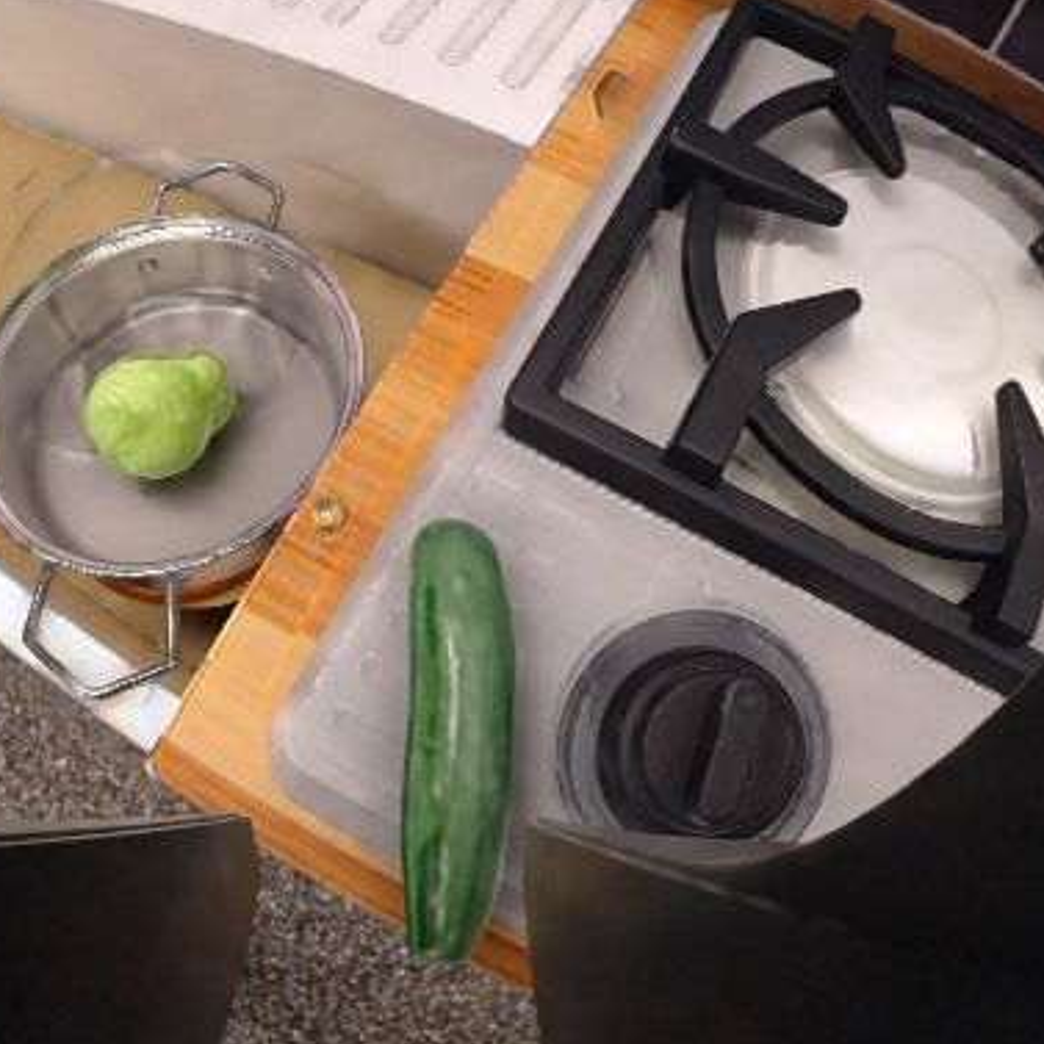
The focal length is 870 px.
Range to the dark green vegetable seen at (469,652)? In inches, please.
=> 5.1
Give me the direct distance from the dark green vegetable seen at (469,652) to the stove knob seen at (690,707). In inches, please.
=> 1.4
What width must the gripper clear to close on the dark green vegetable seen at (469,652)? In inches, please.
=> 0.6
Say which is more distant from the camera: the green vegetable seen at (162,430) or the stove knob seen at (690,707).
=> green vegetable
